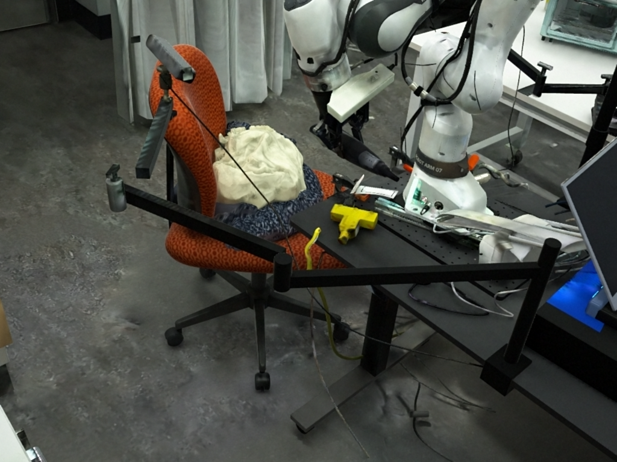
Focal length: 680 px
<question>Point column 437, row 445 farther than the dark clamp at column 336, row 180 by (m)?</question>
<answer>0.31 meters</answer>
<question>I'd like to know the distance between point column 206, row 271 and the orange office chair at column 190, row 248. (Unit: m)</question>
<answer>0.64 meters</answer>
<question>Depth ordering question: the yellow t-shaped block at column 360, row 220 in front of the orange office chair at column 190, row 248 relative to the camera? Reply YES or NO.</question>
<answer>YES</answer>
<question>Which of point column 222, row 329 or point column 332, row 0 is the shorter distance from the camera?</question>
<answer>point column 332, row 0</answer>
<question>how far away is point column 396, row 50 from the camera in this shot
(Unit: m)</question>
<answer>1.14 meters</answer>
